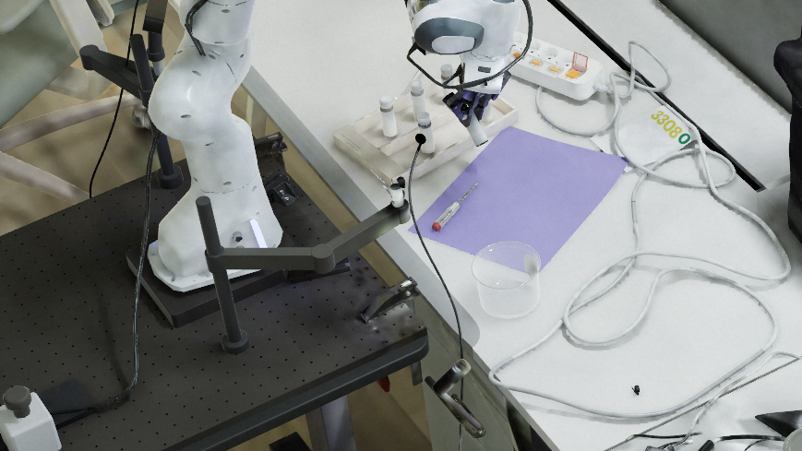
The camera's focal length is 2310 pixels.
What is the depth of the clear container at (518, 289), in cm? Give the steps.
Actual size ≈ 13.0 cm
Opposite edges: (505, 241), (505, 318)
Apparent size = 318 - 241 = 77 px
Depth = focal length * actual size / apparent size = 2310 * 13.0 / 77 = 390.0 cm
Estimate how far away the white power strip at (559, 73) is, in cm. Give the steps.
Actual size ≈ 8.3 cm
Opposite edges: (553, 91), (569, 50)
Apparent size = sqrt((569 - 553)^2 + (91 - 50)^2) = 44 px
Depth = focal length * actual size / apparent size = 2310 * 8.3 / 44 = 435.8 cm
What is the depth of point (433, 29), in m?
3.665
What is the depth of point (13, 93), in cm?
483.1
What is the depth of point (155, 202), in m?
3.994
